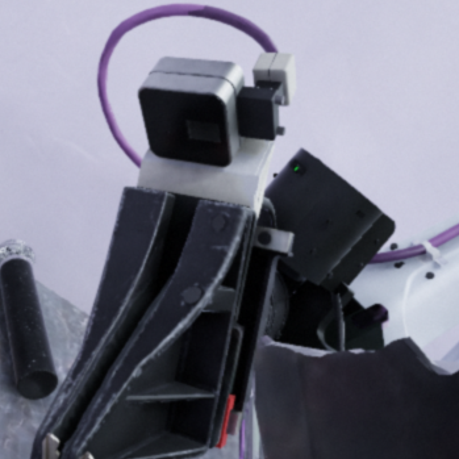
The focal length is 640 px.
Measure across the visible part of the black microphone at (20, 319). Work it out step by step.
Real span ≈ 3.8 cm
Endpoints: (6, 323), (43, 315)
Span in the image = √((43 - 6)² + (323 - 315)²) = 38 px
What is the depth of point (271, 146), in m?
0.30
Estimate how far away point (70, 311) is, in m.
0.80
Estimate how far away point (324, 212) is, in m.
0.33
